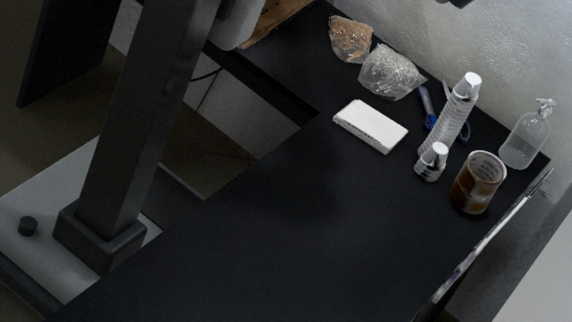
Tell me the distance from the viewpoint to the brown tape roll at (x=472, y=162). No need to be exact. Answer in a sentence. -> The photo places the brown tape roll at (x=472, y=162) at a depth of 2.7m.
